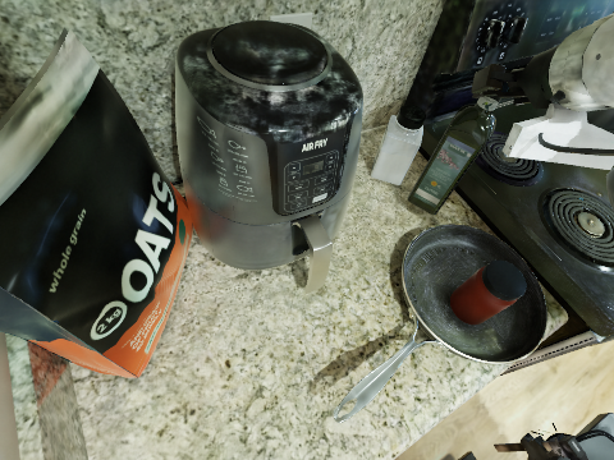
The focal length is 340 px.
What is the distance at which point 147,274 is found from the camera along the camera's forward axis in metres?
0.439

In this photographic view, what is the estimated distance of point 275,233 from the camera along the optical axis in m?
0.482

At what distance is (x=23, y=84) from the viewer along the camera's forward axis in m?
0.450

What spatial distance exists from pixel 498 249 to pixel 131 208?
25.77 inches

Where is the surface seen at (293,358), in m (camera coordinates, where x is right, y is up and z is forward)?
(-0.020, -0.202, 0.532)

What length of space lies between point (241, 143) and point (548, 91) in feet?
1.169

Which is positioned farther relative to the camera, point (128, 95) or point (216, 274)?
point (216, 274)

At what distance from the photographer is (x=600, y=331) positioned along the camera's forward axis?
59.1cm

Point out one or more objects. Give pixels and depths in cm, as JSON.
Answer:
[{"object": "small white container", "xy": [395, 141], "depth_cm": 66.9}, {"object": "air fryer", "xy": [276, 239], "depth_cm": 49.7}, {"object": "dark green oil bottle", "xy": [480, 124], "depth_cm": 54.5}, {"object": "pan", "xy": [422, 279], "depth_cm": 63.2}]

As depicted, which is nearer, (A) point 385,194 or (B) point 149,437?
(B) point 149,437

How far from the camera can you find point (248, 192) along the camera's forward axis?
1.355 ft

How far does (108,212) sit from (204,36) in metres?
0.243

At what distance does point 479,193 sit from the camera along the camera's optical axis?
2.386 feet

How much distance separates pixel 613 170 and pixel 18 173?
54.0 cm

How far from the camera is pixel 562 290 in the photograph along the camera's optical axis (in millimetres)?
630

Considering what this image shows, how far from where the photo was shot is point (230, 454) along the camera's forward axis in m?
0.456

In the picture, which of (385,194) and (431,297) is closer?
(431,297)

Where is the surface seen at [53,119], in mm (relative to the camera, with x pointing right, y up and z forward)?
(-237, 104, 332)
